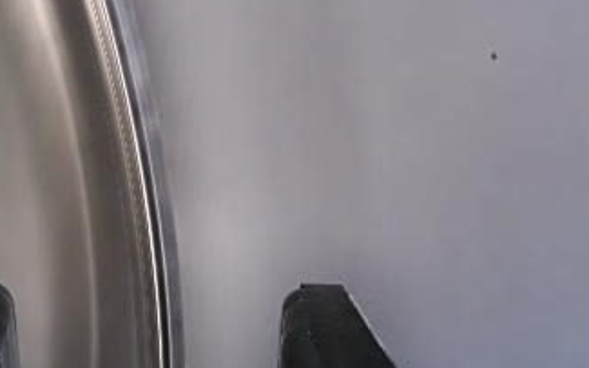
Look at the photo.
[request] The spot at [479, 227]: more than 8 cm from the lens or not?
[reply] Yep
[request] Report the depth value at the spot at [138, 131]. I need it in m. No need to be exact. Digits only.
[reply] 0.10
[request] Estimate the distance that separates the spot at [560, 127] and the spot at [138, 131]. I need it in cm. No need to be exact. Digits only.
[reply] 4
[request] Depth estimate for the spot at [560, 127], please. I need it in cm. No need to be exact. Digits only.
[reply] 10
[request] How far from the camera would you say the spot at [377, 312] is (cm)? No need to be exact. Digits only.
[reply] 11
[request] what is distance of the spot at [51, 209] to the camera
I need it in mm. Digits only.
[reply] 128
